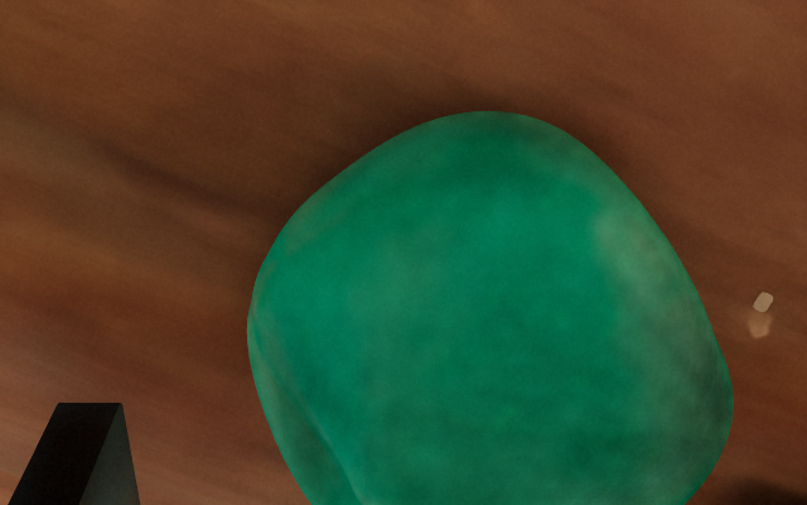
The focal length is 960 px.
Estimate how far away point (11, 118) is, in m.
0.15
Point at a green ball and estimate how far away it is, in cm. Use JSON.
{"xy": [410, 381], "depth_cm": 10.7}
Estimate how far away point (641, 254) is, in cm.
11.2
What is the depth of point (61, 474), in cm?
9.6
